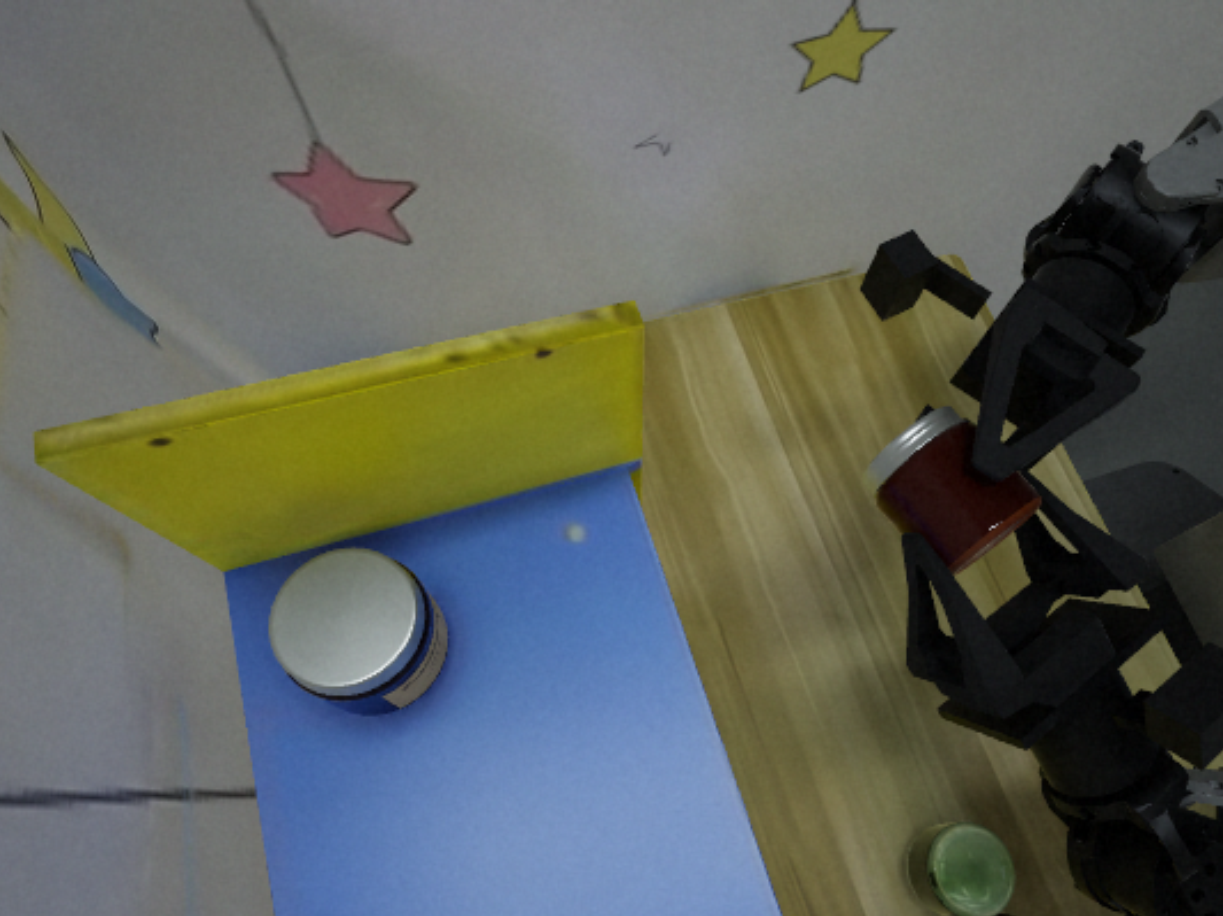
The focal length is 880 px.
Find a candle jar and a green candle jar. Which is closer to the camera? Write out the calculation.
Candle jar: pixel (939, 515), depth: about 40.6 cm
Green candle jar: pixel (980, 889), depth: about 60.2 cm
Comparison: 40.6 < 60.2
Answer: candle jar
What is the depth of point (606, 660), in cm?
42.0
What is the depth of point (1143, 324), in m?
0.484
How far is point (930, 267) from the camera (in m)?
0.463
